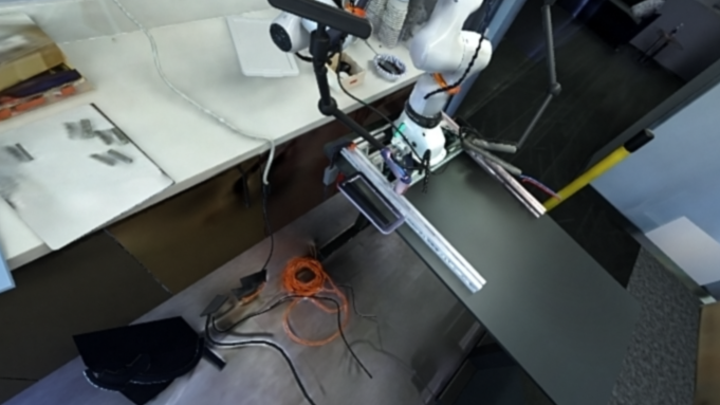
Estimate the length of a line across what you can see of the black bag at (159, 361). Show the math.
True size ~ 48.8 cm
Opposite edges: (85, 375), (213, 352)
Size in pixels = sqrt((213 - 85)**2 + (375 - 352)**2) = 130 px
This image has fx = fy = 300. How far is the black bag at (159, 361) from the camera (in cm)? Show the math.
Depth = focal length * true size / size in pixels = 300 * 48.8 / 130 = 112.6 cm
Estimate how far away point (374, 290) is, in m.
1.75
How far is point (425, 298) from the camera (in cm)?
182.6
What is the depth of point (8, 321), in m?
0.79
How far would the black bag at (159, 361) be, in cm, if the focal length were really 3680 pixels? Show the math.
Depth = focal length * true size / size in pixels = 3680 * 48.8 / 130 = 1381.4 cm
